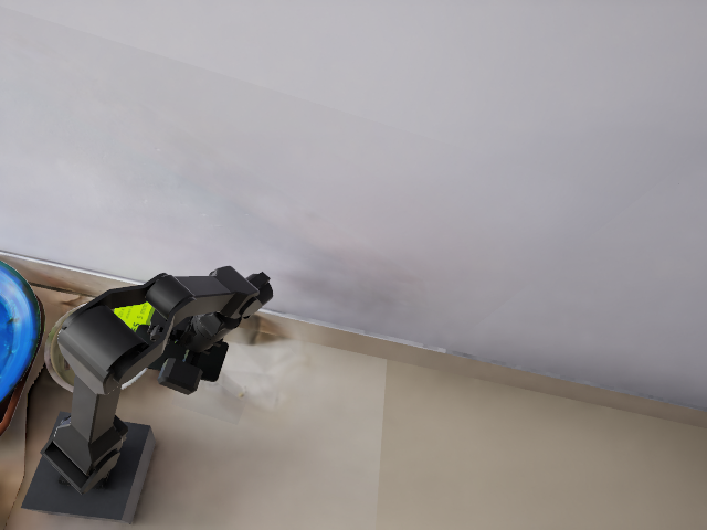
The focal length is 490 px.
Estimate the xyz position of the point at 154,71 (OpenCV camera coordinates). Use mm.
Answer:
(-218, -212, 538)

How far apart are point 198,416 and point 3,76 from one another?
671 mm

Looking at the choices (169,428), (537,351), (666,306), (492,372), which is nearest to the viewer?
(666,306)

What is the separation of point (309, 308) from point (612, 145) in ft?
2.045

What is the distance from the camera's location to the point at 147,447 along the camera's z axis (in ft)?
2.746

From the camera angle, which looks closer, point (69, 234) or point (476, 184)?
point (476, 184)

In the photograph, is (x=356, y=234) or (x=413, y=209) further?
(x=356, y=234)

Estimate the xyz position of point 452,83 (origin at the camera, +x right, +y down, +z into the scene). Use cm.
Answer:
(10.2, -18.8, 50.8)

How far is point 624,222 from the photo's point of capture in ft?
2.173

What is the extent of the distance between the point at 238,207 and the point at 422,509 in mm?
727

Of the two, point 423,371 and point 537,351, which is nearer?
point 537,351

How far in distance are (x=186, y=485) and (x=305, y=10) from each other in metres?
0.838

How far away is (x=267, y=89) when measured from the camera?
1.779 feet

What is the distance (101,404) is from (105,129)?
0.338 metres

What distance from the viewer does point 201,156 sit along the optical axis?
2.119ft

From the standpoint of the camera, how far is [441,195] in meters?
0.659

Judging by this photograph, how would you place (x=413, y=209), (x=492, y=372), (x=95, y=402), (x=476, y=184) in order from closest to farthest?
(x=95, y=402), (x=476, y=184), (x=413, y=209), (x=492, y=372)

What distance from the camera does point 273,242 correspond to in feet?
2.630

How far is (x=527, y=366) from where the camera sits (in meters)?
1.119

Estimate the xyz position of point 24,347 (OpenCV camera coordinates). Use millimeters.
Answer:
(-569, 143, 851)

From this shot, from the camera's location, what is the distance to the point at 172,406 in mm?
976

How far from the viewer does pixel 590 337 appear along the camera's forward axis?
962 millimetres

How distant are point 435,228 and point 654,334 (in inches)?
20.47
